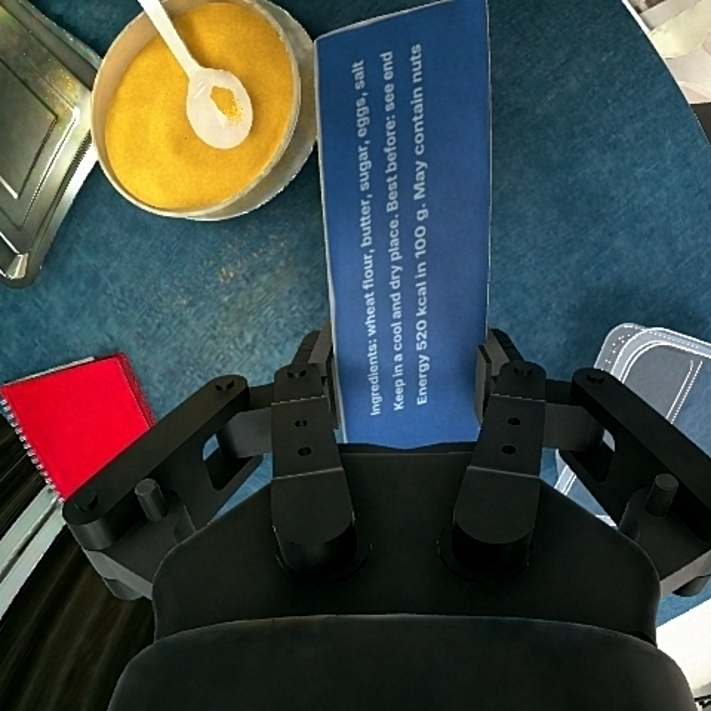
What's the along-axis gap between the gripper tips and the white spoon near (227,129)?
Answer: That'd be 90 mm.
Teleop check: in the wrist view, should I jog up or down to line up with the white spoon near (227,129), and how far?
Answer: Nudge it 77 mm up.
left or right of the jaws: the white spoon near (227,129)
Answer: Easy: left.
